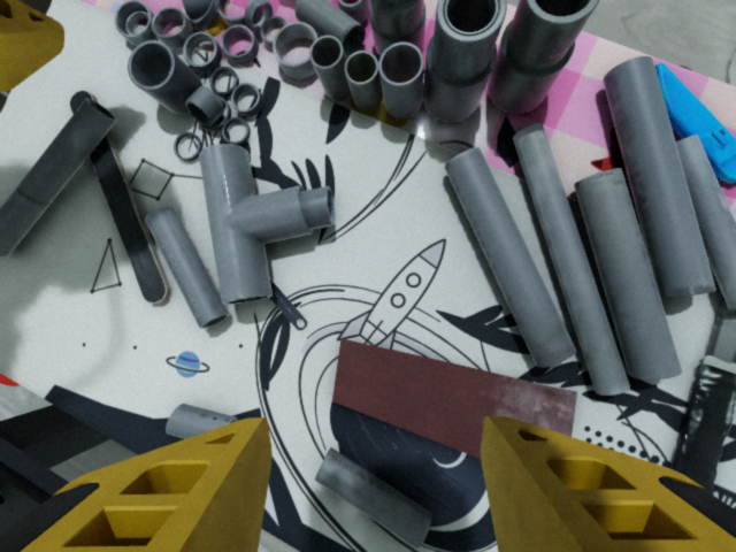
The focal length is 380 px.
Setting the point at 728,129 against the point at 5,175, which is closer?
the point at 728,129

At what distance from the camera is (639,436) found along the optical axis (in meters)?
0.242

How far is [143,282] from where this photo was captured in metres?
0.282

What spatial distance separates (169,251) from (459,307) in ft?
0.669

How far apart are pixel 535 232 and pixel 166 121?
0.285 metres

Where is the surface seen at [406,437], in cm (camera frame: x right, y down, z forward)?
(2.6, 11.1, 26.0)

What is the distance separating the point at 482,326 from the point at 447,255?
5.3 centimetres

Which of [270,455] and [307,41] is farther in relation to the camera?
[307,41]

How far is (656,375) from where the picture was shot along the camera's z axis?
0.715ft

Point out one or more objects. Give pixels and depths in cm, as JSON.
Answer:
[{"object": "grey short pipe", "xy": [334, 478], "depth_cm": 24.2}, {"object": "grey pipe ring", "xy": [282, 43], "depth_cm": 27.7}]

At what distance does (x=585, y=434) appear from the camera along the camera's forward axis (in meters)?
0.246

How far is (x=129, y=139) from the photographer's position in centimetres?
29.6

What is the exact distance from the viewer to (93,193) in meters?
0.298

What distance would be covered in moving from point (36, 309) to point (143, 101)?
18.5 centimetres

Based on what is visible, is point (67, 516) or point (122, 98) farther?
point (122, 98)

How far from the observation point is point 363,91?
0.248 m

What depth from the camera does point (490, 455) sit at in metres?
0.086

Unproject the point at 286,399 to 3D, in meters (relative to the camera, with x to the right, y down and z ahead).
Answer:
(-0.058, 0.089, 0.272)
